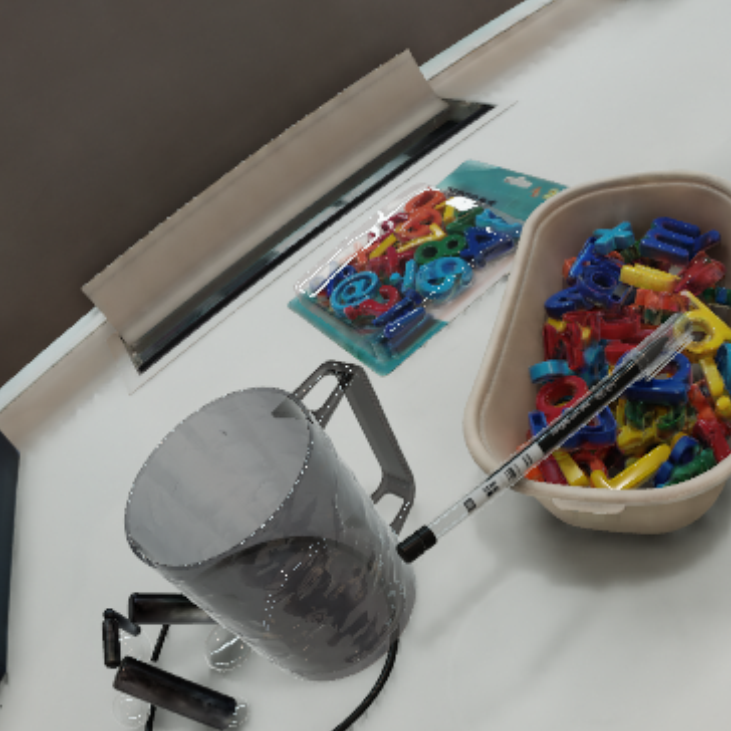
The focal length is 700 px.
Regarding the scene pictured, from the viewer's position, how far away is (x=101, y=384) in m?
0.525

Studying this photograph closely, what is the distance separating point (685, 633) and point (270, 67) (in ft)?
1.804

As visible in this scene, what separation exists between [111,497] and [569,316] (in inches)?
11.53

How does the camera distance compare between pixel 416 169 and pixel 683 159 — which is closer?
pixel 683 159

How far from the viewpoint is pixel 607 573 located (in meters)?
0.241

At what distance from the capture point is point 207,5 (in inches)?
21.01

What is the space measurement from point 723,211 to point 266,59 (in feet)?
1.409

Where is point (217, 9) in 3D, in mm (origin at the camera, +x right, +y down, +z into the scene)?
(-114, -311, 539)

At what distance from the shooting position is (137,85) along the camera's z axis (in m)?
0.534

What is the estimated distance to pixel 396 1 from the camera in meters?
0.614

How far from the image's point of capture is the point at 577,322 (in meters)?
0.294

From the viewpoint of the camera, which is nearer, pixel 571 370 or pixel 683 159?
pixel 571 370

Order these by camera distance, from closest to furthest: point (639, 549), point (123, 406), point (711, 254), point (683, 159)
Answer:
point (639, 549)
point (711, 254)
point (683, 159)
point (123, 406)

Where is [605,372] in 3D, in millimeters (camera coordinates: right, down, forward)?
(104, 1, 289)

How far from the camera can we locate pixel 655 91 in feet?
1.539

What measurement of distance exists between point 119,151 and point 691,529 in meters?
0.513

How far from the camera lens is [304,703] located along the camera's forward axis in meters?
0.253
